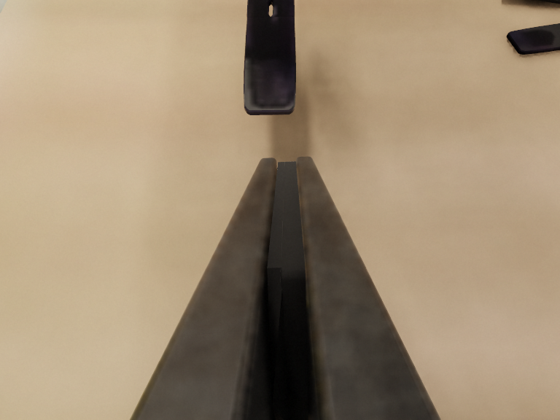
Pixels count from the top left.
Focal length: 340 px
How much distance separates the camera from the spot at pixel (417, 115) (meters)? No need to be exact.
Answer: 0.18 meters.
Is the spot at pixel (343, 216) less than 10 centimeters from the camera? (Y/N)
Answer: N.
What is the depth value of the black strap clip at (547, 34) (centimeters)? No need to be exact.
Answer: 20 centimeters.
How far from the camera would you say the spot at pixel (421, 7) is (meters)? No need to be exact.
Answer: 0.22 meters.
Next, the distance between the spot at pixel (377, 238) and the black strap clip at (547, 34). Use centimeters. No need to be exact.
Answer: 17 centimeters.
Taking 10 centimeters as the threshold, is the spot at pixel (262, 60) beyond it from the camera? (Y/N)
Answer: Y.
